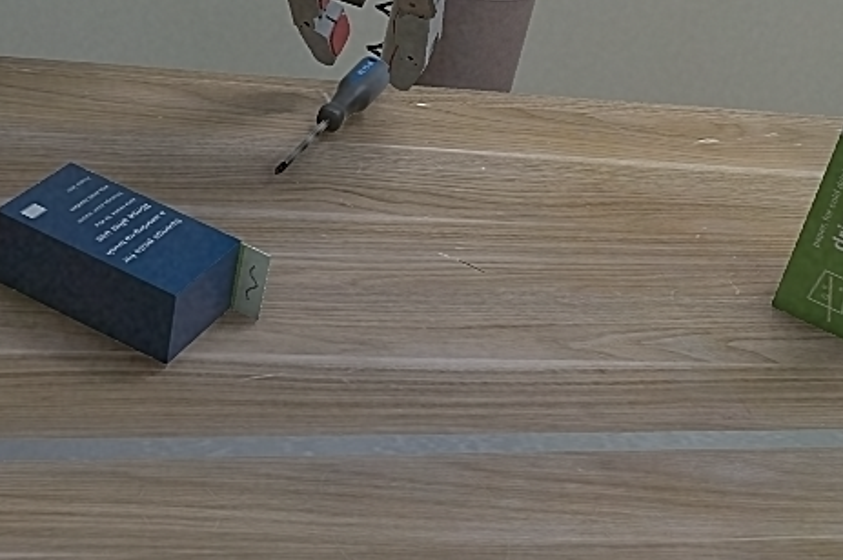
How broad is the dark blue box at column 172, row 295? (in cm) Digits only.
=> 9.9
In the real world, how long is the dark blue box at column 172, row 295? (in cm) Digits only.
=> 16.4
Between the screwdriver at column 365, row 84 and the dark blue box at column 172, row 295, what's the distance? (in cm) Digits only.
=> 40.2
